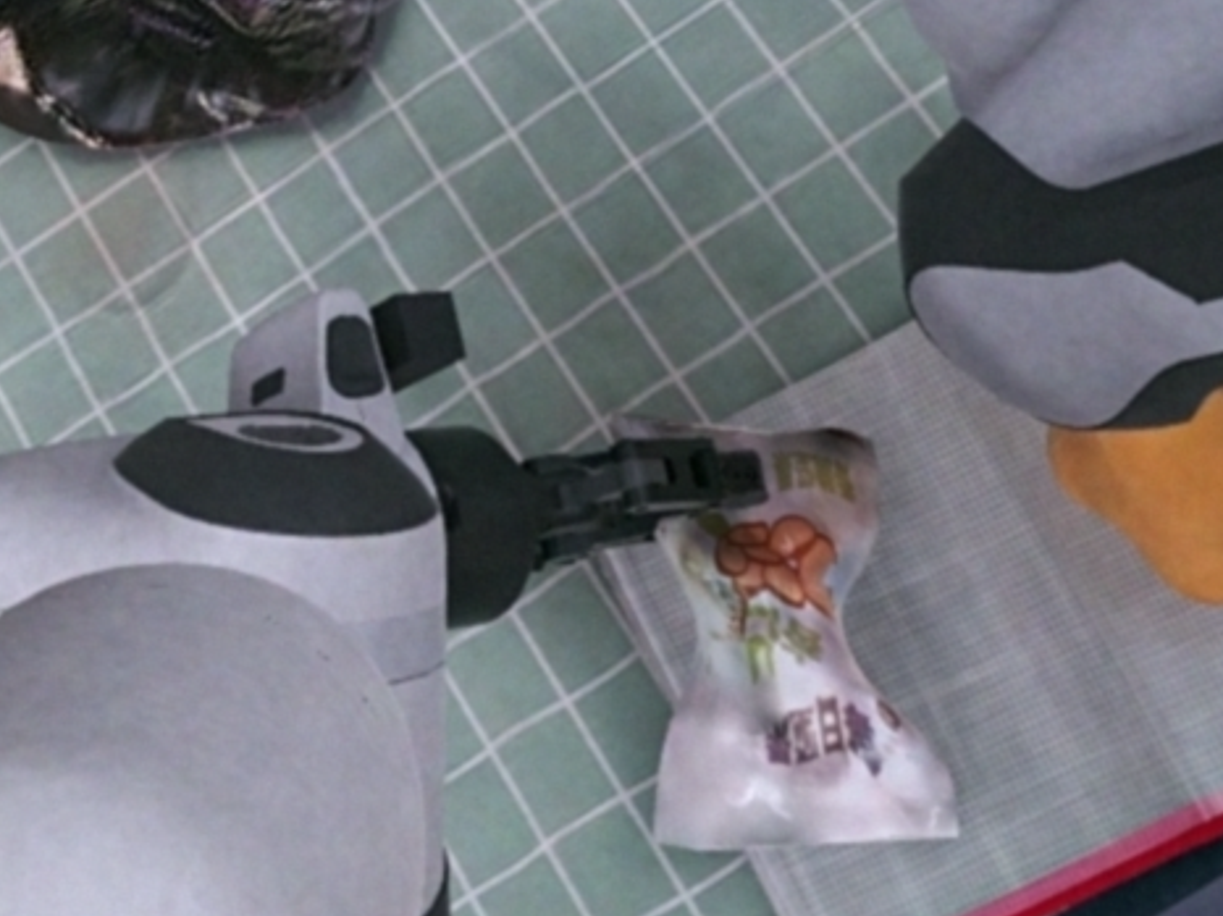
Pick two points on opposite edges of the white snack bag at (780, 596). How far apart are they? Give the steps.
Real size ≈ 16.5 cm
Endpoints: (762, 430), (808, 844)
Size in pixels = √((808 - 762)² + (844 - 430)²) = 417 px
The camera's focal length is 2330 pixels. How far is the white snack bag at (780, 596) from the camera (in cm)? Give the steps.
Depth = focal length × real size / size in pixels = 2330 × 16.5 / 417 = 92.2 cm
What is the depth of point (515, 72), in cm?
108.8
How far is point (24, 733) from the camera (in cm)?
37.0
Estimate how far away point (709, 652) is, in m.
0.931
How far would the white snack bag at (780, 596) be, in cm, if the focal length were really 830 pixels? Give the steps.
Depth = focal length × real size / size in pixels = 830 × 16.5 / 417 = 32.8 cm
